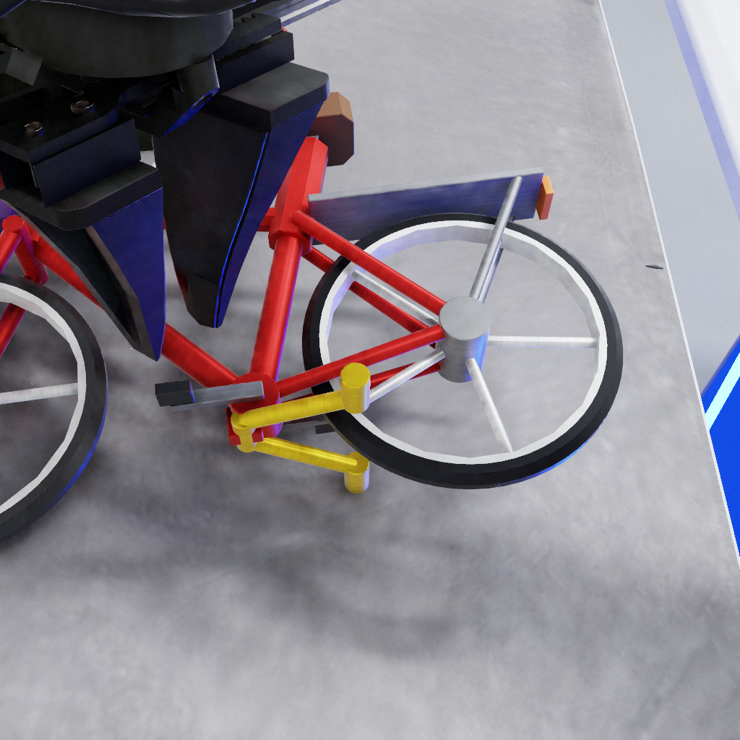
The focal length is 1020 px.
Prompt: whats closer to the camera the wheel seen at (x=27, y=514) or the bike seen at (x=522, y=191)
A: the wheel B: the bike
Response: A

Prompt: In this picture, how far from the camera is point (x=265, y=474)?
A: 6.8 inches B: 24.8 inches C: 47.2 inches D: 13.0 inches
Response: D

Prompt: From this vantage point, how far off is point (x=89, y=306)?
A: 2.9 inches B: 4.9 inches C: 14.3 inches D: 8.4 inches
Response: C

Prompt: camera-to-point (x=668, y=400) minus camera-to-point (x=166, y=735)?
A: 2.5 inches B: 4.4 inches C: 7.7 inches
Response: B

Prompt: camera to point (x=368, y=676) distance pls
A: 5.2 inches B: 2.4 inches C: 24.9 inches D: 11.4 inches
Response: D

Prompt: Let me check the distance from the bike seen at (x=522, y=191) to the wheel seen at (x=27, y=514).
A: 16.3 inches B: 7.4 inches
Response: B

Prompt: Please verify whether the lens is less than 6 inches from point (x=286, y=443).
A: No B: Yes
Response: A

